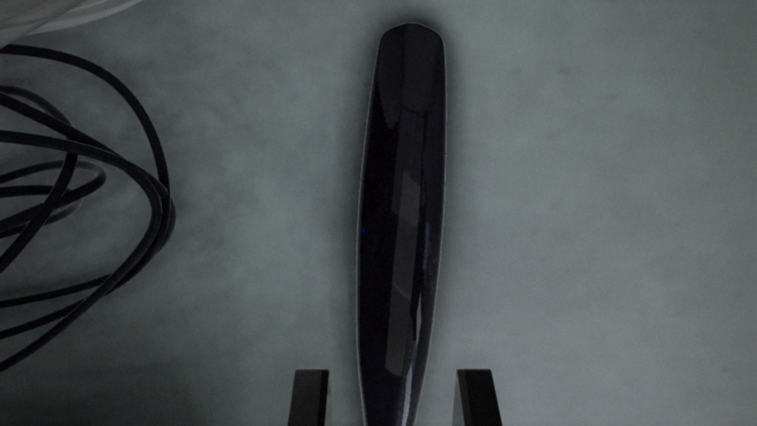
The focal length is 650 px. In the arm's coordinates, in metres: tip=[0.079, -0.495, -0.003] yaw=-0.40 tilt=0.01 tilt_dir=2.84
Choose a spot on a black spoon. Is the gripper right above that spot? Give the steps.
Black spoon: at (400, 73)
Going straight down, the gripper lands at: (391, 355)
Offset right in the picture ≈ 0.002 m
Offset up in the picture ≈ 0.063 m
Picture right, in the arm's axes = (cos(yaw), sin(yaw)) = (cos(-0.40), sin(-0.40)) = (0.921, -0.389)
Picture up, in the arm's axes = (-sin(yaw), cos(yaw)) = (0.389, 0.921)
Move = offset right · picture right + offset up · picture up = 0.002 · (0.921, -0.389) + 0.063 · (0.389, 0.921) = (0.026, 0.057) m
Target = tip + move = (0.079, -0.495) + (0.026, 0.057) = (0.105, -0.438) m
Length of the move = √(0.026² + 0.057²) = 0.063 m
Lined up (within 0.02 m)? 0.063 ≥ 0.02, so no
